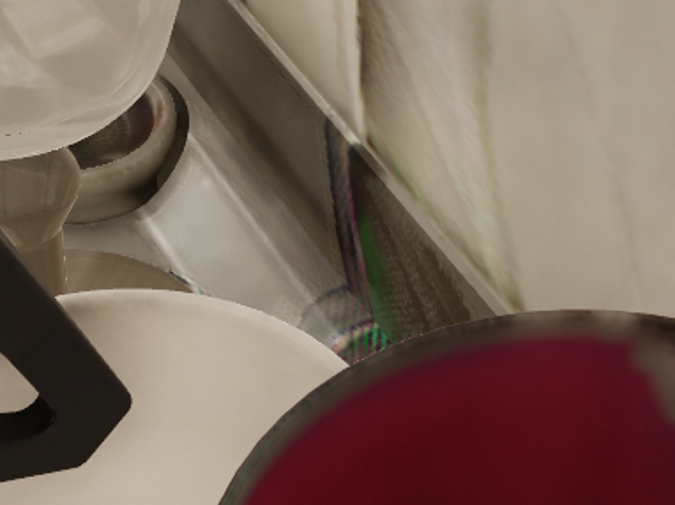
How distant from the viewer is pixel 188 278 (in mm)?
408

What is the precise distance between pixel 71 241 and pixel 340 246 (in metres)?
0.071

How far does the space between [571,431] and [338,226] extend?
0.600 feet

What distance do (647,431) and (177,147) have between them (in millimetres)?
243

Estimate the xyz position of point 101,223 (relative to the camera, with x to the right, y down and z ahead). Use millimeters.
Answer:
(-60, -7, 423)

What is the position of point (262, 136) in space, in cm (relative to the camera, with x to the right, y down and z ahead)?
(-1.9, -2.9, 41.8)

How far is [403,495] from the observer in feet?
0.694

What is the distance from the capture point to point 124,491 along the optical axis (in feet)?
0.970

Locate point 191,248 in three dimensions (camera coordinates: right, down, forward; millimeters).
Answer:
(-36, -1, 414)

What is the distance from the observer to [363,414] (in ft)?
0.653

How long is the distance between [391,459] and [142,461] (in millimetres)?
93

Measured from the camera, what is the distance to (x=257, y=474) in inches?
7.29

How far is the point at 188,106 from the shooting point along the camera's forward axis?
1.465ft

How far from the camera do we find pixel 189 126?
44.0cm

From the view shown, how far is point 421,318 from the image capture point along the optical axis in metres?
0.364

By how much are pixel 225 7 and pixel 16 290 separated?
0.210 meters

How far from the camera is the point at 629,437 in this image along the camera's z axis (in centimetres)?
21.2
